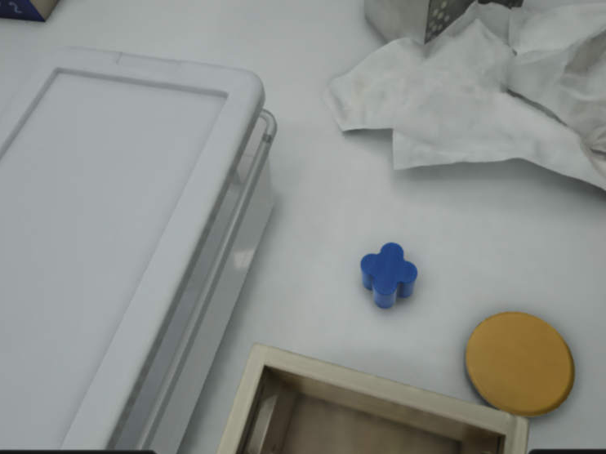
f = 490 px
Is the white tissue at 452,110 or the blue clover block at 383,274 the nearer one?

The blue clover block.

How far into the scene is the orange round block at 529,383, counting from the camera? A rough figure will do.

Around 14 inches.

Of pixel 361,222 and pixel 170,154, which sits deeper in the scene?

Pixel 361,222.

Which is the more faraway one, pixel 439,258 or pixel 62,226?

Pixel 439,258.

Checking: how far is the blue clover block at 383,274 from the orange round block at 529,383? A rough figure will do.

Around 5 inches.

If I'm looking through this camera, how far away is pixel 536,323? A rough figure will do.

Around 14 inches.

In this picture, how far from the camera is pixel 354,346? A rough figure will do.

Around 15 inches.

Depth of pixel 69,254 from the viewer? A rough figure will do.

Around 12 inches.

